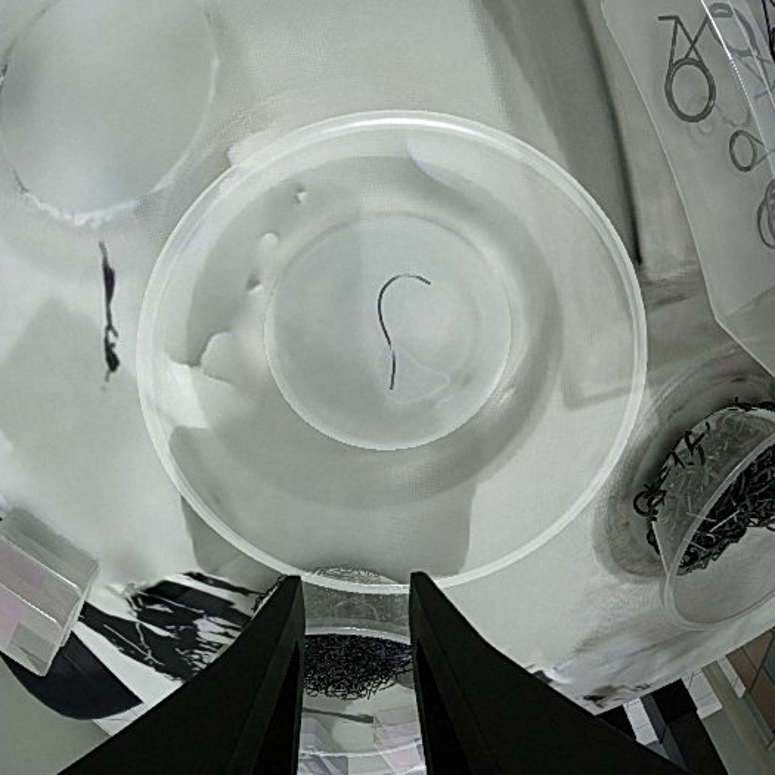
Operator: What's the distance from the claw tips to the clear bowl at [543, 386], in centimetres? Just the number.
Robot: 7.8
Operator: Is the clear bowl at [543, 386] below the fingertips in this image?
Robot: no
